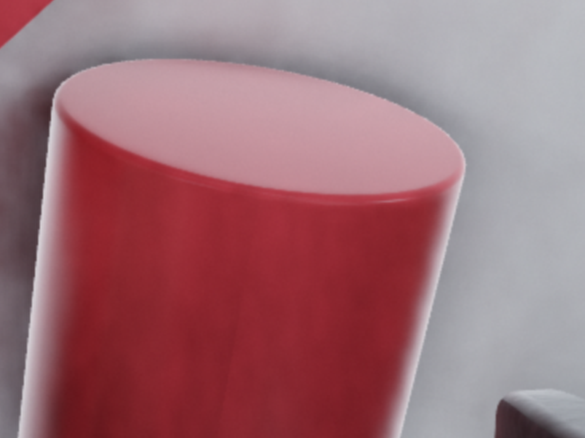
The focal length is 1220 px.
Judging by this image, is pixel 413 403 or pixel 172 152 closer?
pixel 172 152

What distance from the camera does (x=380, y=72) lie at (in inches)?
4.92

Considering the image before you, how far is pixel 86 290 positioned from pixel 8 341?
3.6cm

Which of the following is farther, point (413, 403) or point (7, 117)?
point (413, 403)

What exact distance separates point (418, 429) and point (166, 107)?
59mm

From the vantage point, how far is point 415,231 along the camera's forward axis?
0.10 metres

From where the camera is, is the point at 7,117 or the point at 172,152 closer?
the point at 172,152

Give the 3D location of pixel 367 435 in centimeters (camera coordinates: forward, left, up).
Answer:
(10.2, -0.6, -1.8)

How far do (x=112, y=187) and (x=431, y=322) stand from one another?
0.186 feet

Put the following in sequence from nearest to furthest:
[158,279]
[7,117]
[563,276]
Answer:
[158,279] < [7,117] < [563,276]

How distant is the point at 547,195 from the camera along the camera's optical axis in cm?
13.5

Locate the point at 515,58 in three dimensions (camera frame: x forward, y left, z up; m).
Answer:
(0.127, -0.023, 0.017)

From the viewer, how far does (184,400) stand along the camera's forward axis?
95 millimetres

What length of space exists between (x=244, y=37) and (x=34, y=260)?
3.2 cm

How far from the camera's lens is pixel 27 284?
0.13 m

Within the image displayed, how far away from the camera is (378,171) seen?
0.10 m

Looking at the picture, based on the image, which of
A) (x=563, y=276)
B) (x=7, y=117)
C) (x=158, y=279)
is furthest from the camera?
(x=563, y=276)

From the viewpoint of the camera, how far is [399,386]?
0.10 meters

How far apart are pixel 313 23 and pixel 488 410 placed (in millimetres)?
53

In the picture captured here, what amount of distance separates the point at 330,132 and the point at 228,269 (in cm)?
1.9

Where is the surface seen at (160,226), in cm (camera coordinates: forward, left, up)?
(9.1, 1.0, -0.1)

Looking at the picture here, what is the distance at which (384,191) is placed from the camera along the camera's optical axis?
9.2 centimetres

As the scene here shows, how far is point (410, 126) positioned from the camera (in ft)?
0.36
